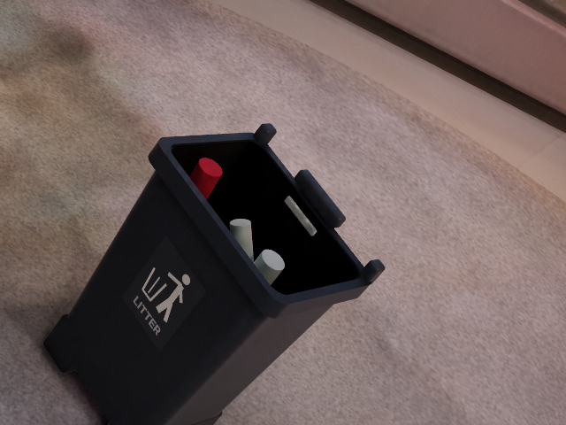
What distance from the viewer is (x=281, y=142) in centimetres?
236.2

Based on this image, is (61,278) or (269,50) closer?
(61,278)

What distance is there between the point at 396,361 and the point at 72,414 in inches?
26.07

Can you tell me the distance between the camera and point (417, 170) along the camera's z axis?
2.622 m

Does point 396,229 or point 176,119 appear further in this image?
point 396,229

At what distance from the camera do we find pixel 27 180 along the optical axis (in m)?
1.837

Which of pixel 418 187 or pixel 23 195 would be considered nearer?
pixel 23 195

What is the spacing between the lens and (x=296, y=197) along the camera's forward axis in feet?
5.119

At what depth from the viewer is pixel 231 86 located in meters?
2.401

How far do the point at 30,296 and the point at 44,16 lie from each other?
670 mm

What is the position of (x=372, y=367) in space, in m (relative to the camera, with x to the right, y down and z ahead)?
(0.136, 0.234, 2.023)

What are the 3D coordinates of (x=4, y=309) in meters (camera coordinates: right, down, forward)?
(-0.339, 0.118, 1.624)

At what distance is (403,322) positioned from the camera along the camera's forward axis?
2171mm

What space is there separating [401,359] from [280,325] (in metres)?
0.659

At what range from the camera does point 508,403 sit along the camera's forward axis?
219.0 centimetres

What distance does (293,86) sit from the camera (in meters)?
2.555

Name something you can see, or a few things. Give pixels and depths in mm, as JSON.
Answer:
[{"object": "black litter bin", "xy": [192, 256], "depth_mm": 1445}]

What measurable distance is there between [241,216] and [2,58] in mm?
602
